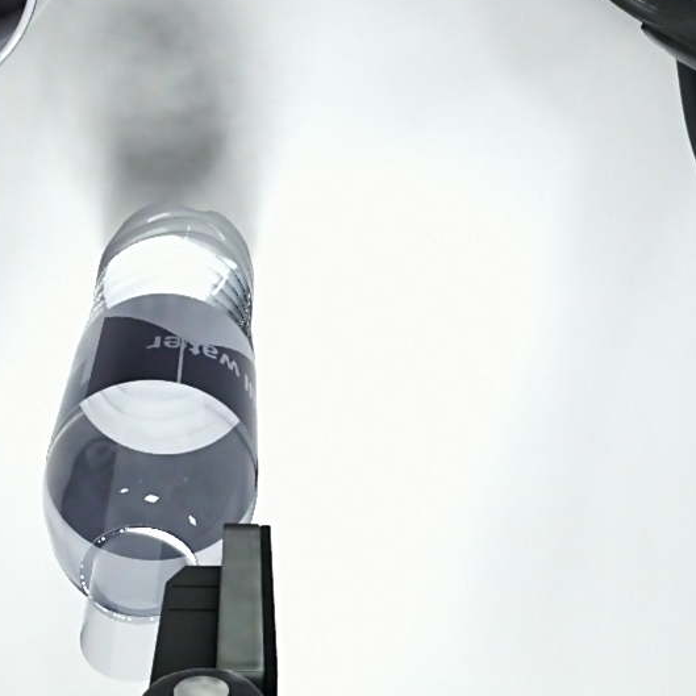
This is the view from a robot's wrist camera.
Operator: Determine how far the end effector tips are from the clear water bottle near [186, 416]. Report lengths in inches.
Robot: 6.9 in
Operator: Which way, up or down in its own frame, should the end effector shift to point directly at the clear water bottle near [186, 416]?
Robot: down
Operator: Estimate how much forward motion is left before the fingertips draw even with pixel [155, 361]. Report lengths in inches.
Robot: 7.4 in
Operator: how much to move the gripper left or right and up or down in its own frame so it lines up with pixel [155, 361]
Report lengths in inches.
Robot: left: 2.4 in / down: 0.8 in
